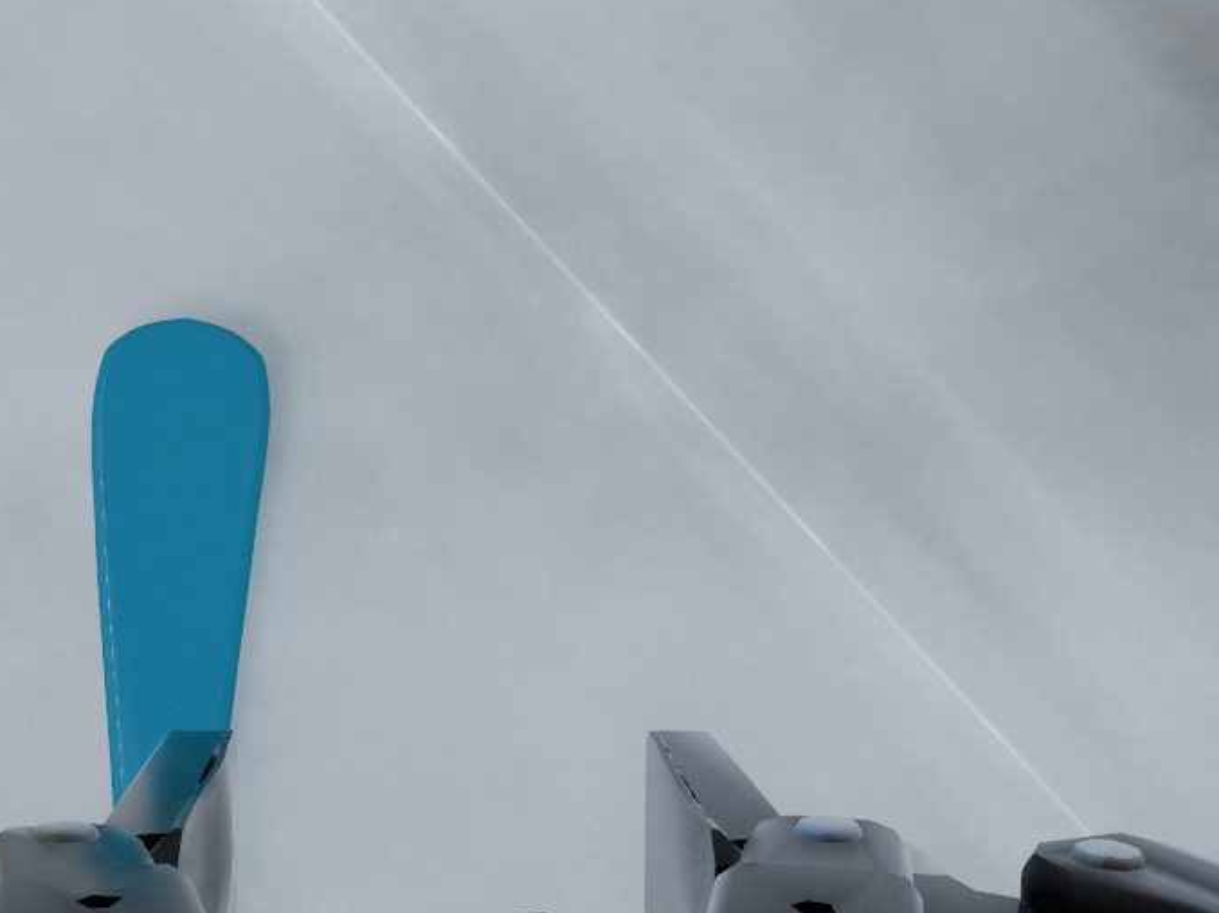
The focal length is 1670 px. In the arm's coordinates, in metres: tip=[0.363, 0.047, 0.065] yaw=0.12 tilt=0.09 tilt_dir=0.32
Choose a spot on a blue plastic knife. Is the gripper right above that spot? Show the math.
Blue plastic knife: pixel (168, 627)
Where the gripper would land: (393, 703)
Offset right in the picture ≈ -0.030 m
Offset up in the picture ≈ 0.013 m
Picture right, in the arm's axes = (cos(yaw), sin(yaw)) = (cos(0.12), sin(0.12)) = (0.993, 0.120)
Picture up, in the arm's axes = (-sin(yaw), cos(yaw)) = (-0.120, 0.993)
Move = offset right * picture right + offset up * picture up = -0.030 * (0.993, 0.120) + 0.013 * (-0.120, 0.993) = (-0.031, 0.009) m
Target = tip + move = (0.363, 0.047) + (-0.031, 0.009) = (0.332, 0.056) m
Distance to move = sqrt((-0.031)^2 + 0.009^2) = 0.032 m
Lined up (within 0.02 m)? 0.032 >= 0.02, so no
